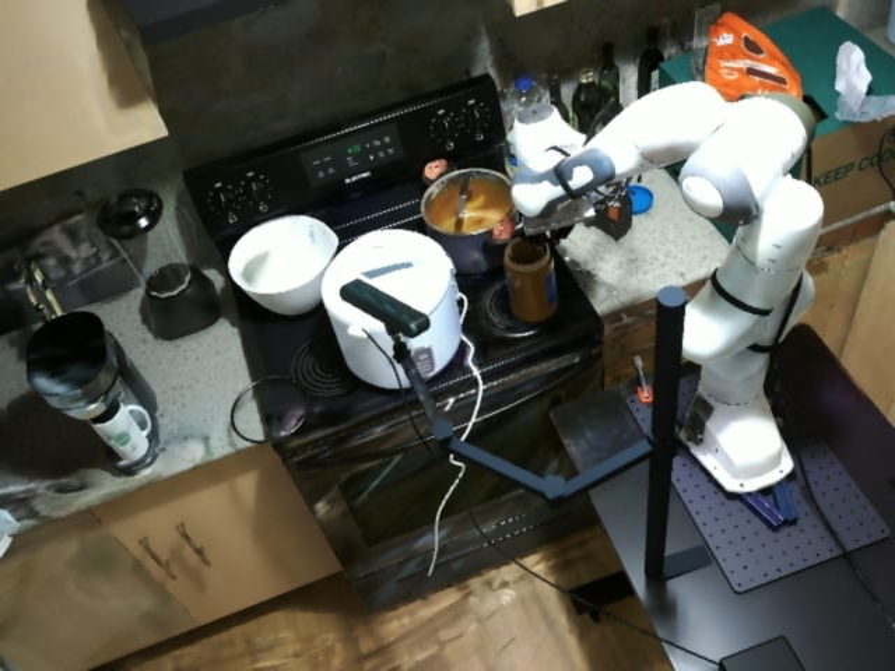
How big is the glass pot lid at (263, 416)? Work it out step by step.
Actual span ~ 17.5 cm
Edge pixels: (242, 438), (299, 381)
Span in the image = sqrt((299 - 242)**2 + (438 - 381)**2) = 81 px
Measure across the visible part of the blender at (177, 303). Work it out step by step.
Actual span ~ 17.4 cm
Edge pixels: (149, 314), (216, 289)
Span in the image = sqrt((216 - 149)**2 + (314 - 289)**2) = 72 px
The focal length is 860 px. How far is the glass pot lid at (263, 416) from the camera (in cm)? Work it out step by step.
Distance from the camera = focal length * actual span / span in the image = 860 * 17.5 / 81 = 185.8 cm
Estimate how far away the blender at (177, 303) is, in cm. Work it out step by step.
Distance from the camera = focal length * actual span / span in the image = 860 * 17.4 / 72 = 207.8 cm
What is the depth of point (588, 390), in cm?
202.9
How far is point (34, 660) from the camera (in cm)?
227.7
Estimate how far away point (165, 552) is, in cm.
213.0
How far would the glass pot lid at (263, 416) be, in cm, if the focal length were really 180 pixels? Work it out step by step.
Distance from the camera = focal length * actual span / span in the image = 180 * 17.5 / 81 = 38.9 cm
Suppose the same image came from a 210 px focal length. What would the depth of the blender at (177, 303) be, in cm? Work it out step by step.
Distance from the camera = focal length * actual span / span in the image = 210 * 17.4 / 72 = 50.7 cm
